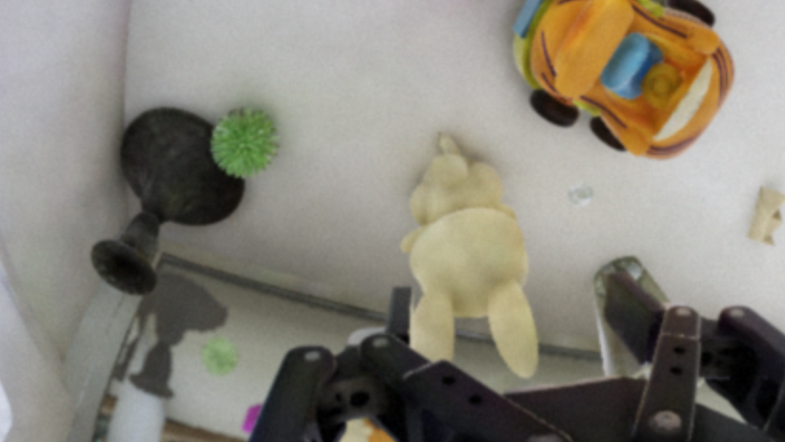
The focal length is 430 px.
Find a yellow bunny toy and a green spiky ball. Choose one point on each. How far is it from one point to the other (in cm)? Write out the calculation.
Yellow bunny toy: pixel (466, 224), depth ≈ 20.3 cm
Green spiky ball: pixel (251, 142), depth ≈ 21.2 cm
Gap in the image plane ≈ 12.0 cm
Depth gap = 21.2 - 20.3 = 0.9 cm
Distance = √(gap in the image plane² + depth gap²) = √(12.0² + 0.9²) = 12.0 cm
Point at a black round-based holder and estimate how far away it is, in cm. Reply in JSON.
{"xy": [150, 161], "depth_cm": 22.4}
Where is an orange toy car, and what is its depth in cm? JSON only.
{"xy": [644, 88], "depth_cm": 18.2}
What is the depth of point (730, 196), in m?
0.295
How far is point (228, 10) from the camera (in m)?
0.191
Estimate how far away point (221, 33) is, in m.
0.198
